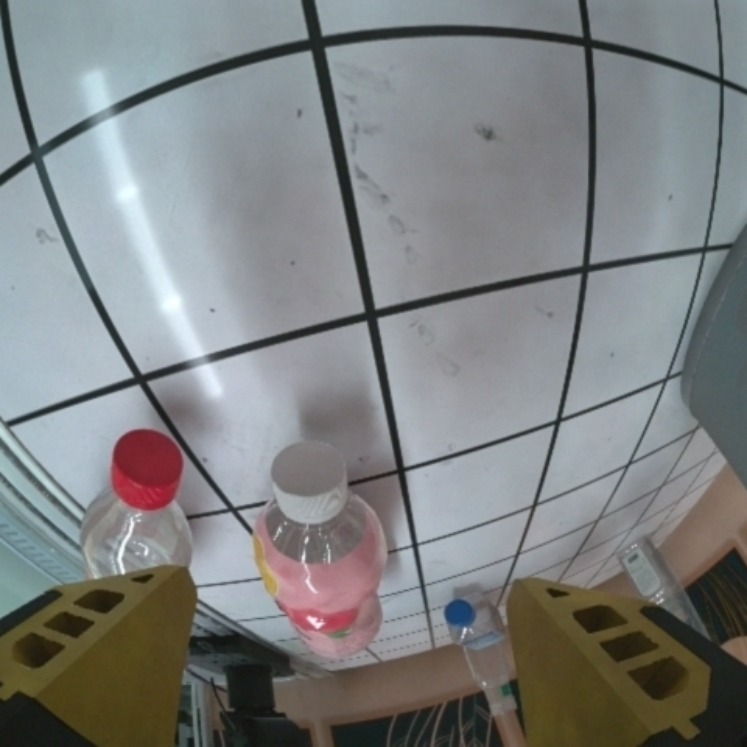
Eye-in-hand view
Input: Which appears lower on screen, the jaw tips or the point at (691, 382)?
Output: the jaw tips
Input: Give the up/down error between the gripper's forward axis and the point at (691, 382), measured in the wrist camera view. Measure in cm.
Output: 0.9 cm up
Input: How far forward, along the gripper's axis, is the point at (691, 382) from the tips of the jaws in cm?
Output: 13.1 cm
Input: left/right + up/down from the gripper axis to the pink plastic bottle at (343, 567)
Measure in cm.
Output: 0.7 cm left, 4.4 cm down
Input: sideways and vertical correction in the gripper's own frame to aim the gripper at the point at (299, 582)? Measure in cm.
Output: 2.5 cm left, 5.0 cm down
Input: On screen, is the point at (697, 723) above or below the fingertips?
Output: below
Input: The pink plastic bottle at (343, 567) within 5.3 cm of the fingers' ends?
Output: nope
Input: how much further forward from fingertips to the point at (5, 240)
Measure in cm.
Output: 3.7 cm
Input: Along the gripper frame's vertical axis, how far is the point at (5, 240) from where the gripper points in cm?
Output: 10.1 cm up
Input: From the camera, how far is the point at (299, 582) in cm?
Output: 14.7 cm
